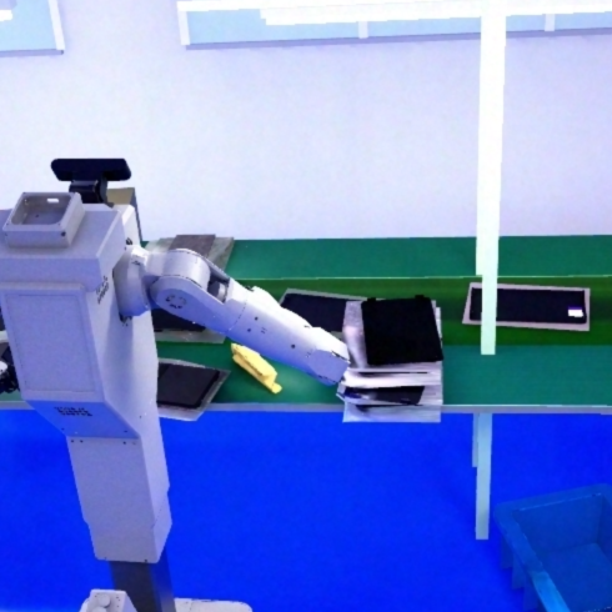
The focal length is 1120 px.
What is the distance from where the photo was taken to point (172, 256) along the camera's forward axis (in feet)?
7.87

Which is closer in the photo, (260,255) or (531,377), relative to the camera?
(531,377)

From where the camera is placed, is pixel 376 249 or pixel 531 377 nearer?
pixel 531 377

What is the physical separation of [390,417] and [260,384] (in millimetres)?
411

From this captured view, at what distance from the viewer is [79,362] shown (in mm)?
2275

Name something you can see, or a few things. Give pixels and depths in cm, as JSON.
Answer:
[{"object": "blue crate", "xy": [596, 565], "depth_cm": 353.3}, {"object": "yellow cloth", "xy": [245, 356], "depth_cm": 321.4}, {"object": "whitish packaging sheet", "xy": [370, 416], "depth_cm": 302.9}]

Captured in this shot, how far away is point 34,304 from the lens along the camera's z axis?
7.276ft

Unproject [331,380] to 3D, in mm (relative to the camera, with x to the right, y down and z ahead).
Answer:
(60, 175, 2635)

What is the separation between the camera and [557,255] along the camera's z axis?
148.47 inches

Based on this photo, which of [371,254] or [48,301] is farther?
[371,254]

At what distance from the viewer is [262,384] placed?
3202 millimetres

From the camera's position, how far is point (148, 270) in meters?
2.38

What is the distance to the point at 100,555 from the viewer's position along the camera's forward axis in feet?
9.10

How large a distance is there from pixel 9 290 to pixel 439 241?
6.613ft

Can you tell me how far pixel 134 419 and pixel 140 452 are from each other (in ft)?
0.36

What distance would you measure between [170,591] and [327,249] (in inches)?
56.21

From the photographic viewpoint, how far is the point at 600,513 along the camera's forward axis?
357.0cm

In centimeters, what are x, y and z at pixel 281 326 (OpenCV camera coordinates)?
(-5.4, 4.6, 248.7)
